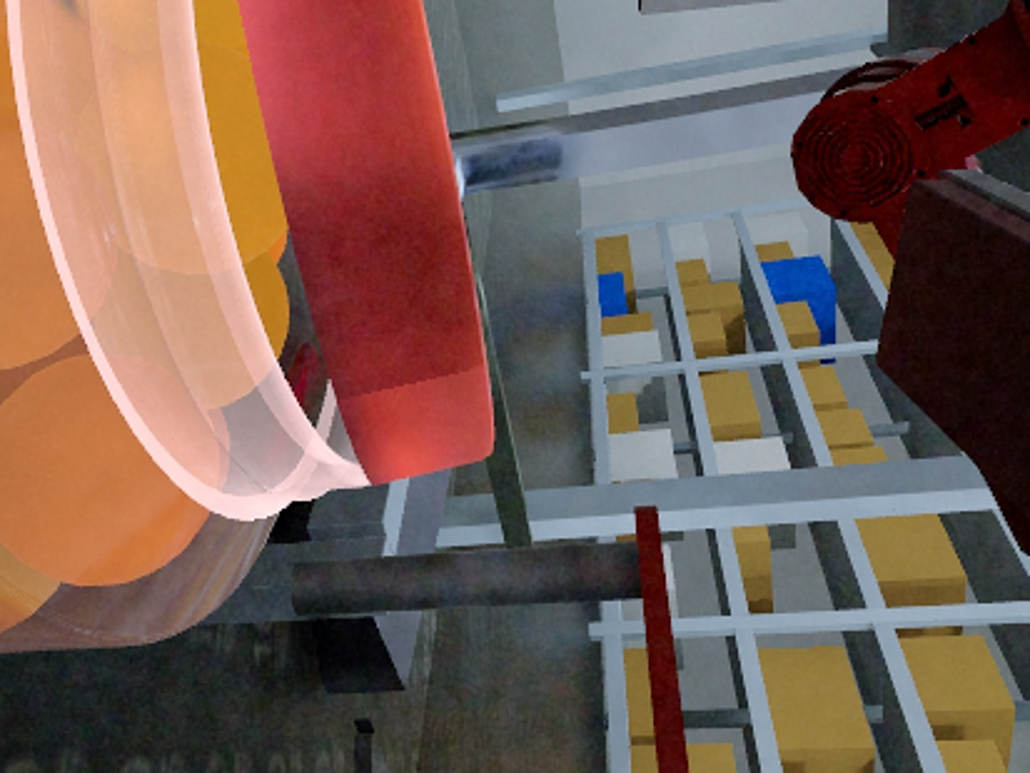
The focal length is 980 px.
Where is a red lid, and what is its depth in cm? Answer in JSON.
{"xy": [375, 91], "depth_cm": 11.5}
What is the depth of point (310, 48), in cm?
11.4
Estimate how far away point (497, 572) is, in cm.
34.8
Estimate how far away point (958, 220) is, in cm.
8.4
